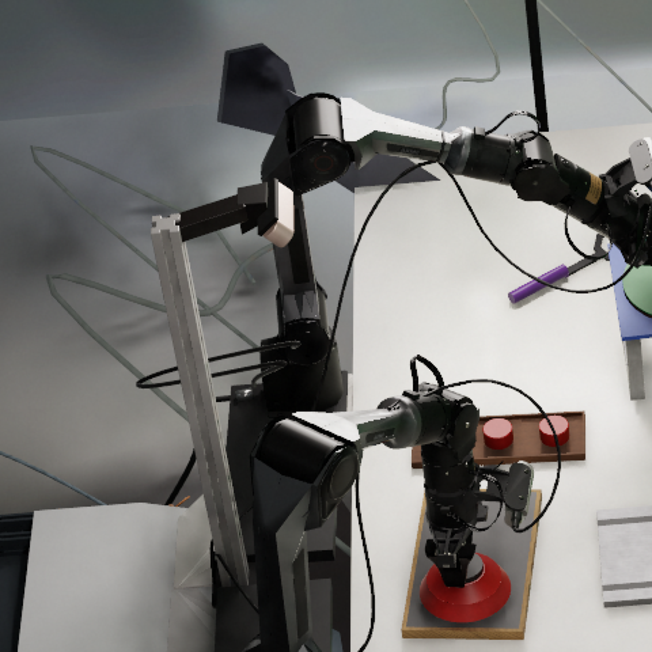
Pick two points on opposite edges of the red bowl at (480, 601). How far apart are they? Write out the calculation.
Actual size ≈ 10.4 cm
Edges: (421, 601), (509, 578)
Apparent size = √((509 − 421)² + (601 − 578)²) = 91 px
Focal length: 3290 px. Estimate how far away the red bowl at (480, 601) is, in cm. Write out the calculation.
Distance from the camera = focal length × actual size ÷ apparent size = 3290 × 10.4 ÷ 91 = 376.0 cm
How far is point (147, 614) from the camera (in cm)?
382.8
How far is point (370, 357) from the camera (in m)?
4.12
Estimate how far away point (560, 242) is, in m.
4.26
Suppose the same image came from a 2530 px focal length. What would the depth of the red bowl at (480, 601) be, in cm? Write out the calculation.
Distance from the camera = focal length × actual size ÷ apparent size = 2530 × 10.4 ÷ 91 = 289.1 cm
